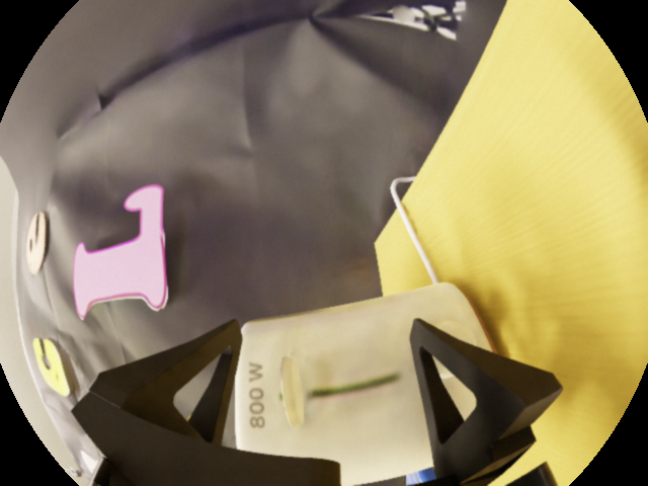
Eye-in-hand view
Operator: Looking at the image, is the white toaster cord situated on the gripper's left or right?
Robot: Right
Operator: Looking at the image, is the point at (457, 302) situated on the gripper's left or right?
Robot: Right
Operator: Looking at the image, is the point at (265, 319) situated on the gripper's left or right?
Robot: Left
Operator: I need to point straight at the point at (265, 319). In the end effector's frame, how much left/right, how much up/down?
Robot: 4.1 cm left, then 2.2 cm down
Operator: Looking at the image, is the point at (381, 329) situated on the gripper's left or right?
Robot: Right
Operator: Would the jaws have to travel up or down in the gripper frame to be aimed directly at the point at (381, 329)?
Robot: Down
